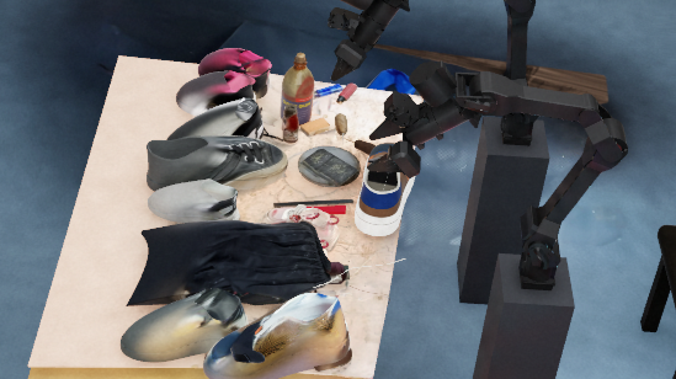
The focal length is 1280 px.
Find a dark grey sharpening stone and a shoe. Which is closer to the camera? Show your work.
Dark grey sharpening stone: at (328, 160), depth ≈ 280.1 cm
Shoe: at (143, 339), depth ≈ 234.5 cm
Depths: 234.5 < 280.1
Closer to the camera: shoe
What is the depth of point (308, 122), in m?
2.91
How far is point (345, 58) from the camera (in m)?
2.63
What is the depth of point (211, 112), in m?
2.79
